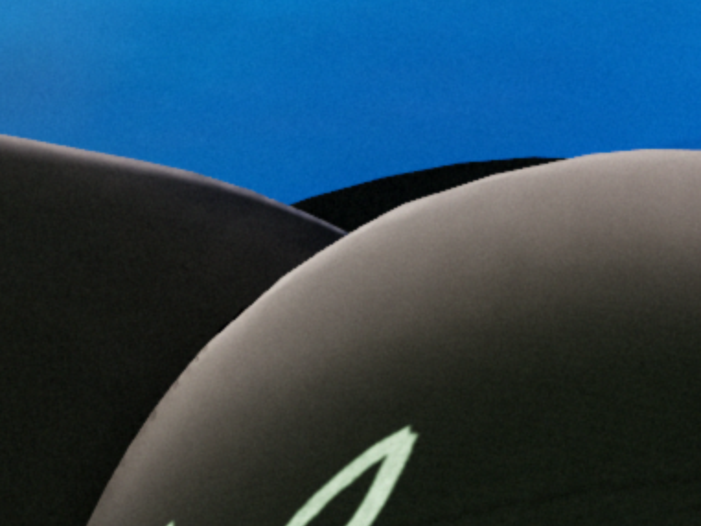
measured depth of the surface at (506, 230) = 54.0 cm.
viewer distance to the surface at (249, 22) = 63.5 cm.
foreground pick, the surface at (385, 339) vs the surface at (280, 162) = The surface at (385, 339).
